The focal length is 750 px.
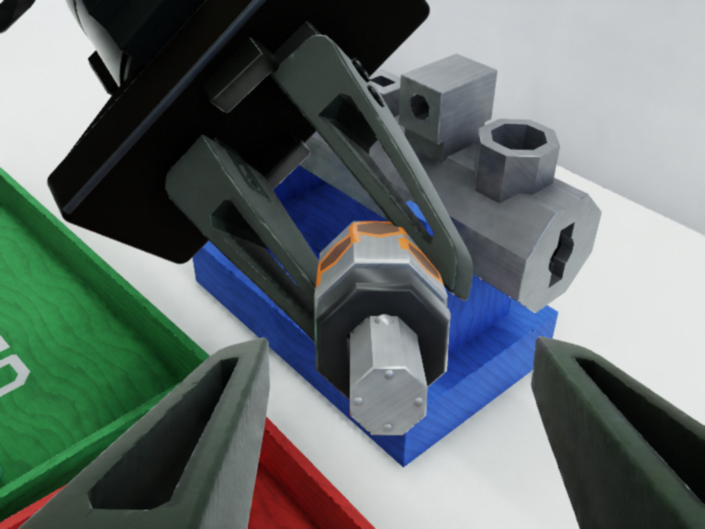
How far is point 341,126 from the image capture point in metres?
0.187

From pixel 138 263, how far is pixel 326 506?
205 millimetres

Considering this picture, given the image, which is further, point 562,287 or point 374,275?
point 562,287

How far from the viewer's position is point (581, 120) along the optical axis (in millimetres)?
478

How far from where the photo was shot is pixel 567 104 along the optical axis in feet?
1.580

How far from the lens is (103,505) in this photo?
75 mm

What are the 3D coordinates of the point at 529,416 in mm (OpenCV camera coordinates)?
(78, 67, 330)

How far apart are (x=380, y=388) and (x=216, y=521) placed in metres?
0.046

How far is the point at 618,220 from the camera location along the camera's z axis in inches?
17.71

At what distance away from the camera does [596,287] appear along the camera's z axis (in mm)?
400

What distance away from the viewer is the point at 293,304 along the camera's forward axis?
6.83 inches

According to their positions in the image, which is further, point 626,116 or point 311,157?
point 626,116

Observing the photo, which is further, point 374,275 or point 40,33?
point 40,33

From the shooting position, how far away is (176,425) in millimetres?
93

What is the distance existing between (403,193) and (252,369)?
179 mm

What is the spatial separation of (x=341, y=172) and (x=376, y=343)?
0.186 metres

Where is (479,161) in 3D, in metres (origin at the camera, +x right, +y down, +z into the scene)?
(0.043, -0.035, 0.253)

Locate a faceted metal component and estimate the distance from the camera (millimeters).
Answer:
(388,340), 125 millimeters
